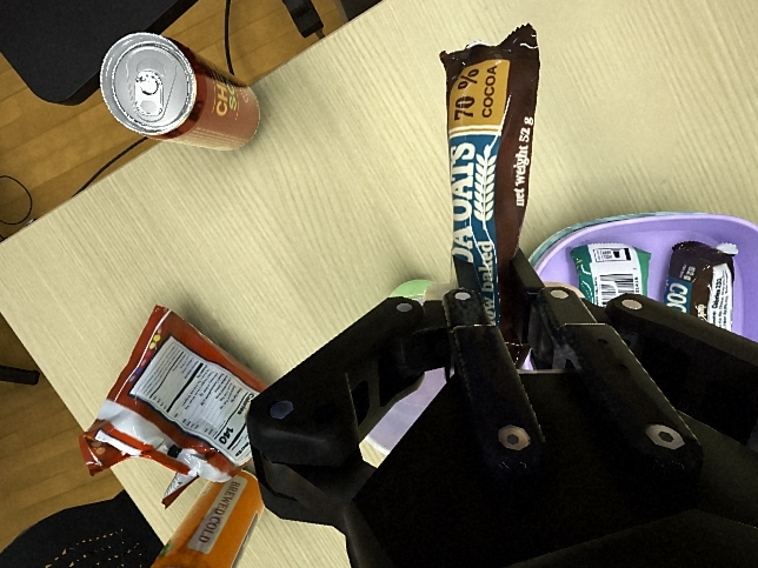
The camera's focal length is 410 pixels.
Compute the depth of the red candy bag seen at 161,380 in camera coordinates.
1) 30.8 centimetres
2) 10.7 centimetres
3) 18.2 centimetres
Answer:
1
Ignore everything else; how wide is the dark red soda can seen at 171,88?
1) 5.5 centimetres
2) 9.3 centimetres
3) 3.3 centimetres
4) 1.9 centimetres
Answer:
1
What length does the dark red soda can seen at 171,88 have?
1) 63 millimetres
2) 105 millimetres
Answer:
2
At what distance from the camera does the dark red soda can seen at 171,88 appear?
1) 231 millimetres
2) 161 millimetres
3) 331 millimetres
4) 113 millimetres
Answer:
1
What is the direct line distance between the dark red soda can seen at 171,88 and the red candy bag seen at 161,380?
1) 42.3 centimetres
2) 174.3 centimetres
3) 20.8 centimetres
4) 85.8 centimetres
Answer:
3
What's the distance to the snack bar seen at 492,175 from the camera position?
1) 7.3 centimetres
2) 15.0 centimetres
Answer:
2
